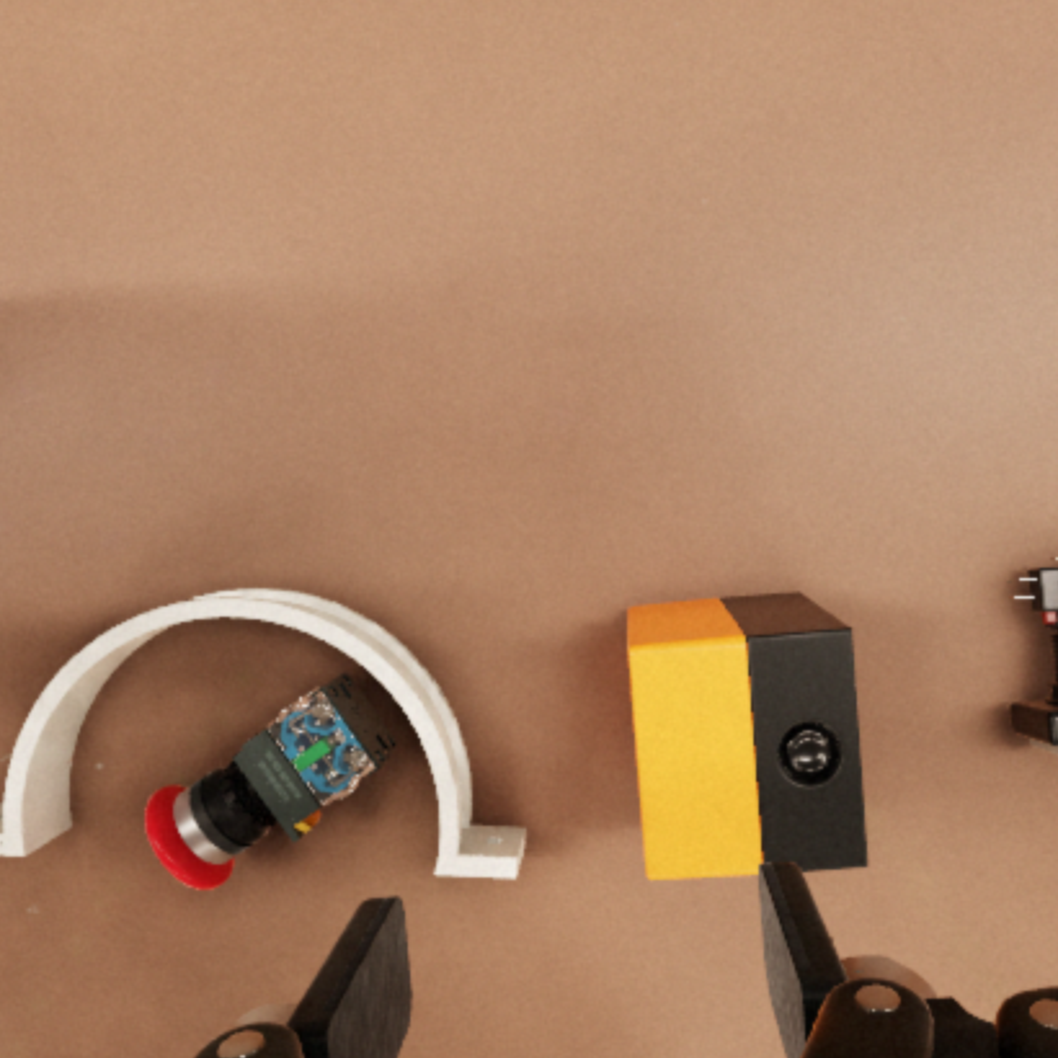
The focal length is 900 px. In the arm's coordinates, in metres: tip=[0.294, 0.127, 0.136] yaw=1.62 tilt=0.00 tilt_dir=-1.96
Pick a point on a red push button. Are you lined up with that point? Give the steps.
Red push button: pixel (215, 832)
Spot straight below the gripper: (608, 682)
Gap right in the picture ≈ -0.134 m
Gap up in the picture ≈ -0.033 m
Picture right, in the arm's axes = (cos(yaw), sin(yaw)) = (cos(1.62), sin(1.62)) = (-0.049, 0.999)
Picture up, in the arm's axes = (-sin(yaw), cos(yaw)) = (-0.999, -0.049)
Move = gap right × picture right + gap up × picture up = -0.134 × (-0.049, 0.999) + (-0.033) × (-0.999, -0.049) = (0.040, -0.132) m
Goal = tip + move = (0.294, 0.127) + (0.040, -0.132) = (0.334, -0.005) m
Length of the move = √(0.040² + (-0.132)²) = 0.138 m
Lined up (within 0.02 m)? 0.138 ≥ 0.02, so no
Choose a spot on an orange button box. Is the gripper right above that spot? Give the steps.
Orange button box: pixel (723, 713)
Spot straight below the gripper: (608, 682)
Gap right in the picture ≈ 0.035 m
Gap up in the picture ≈ 0.007 m (as if seen from straight overhead; perspective puts the point's pixel below the landing spot)
Picture right, in the arm's axes = (cos(yaw), sin(yaw)) = (cos(1.62), sin(1.62)) = (-0.049, 0.999)
Picture up, in the arm's axes = (-sin(yaw), cos(yaw)) = (-0.999, -0.049)
Move = gap right × picture right + gap up × picture up = 0.035 × (-0.049, 0.999) + 0.007 × (-0.999, -0.049) = (-0.009, 0.035) m
Goal = tip + move = (0.294, 0.127) + (-0.009, 0.035) = (0.285, 0.162) m
Length of the move = √((-0.009)² + 0.035²) = 0.036 m
Lined up (within 0.02 m)? 0.036 ≥ 0.02, so no
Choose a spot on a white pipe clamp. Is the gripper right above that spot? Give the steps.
White pipe clamp: pixel (60, 710)
Spot straight below the gripper: (608, 682)
Gap right in the picture ≈ -0.189 m
Gap up in the picture ≈ 0.009 m (as if seen from straight overhead; perspective puts the point's pixel below the landing spot)
Picture right, in the arm's axes = (cos(yaw), sin(yaw)) = (cos(1.62), sin(1.62)) = (-0.049, 0.999)
Picture up, in the arm's axes = (-sin(yaw), cos(yaw)) = (-0.999, -0.049)
Move = gap right × picture right + gap up × picture up = -0.189 × (-0.049, 0.999) + 0.009 × (-0.999, -0.049) = (0.000, -0.189) m
Goal = tip + move = (0.294, 0.127) + (0.000, -0.189) = (0.294, -0.062) m
Length of the move = √(0.000² + (-0.189)²) = 0.189 m
Lined up (within 0.02 m)? 0.189 ≥ 0.02, so no
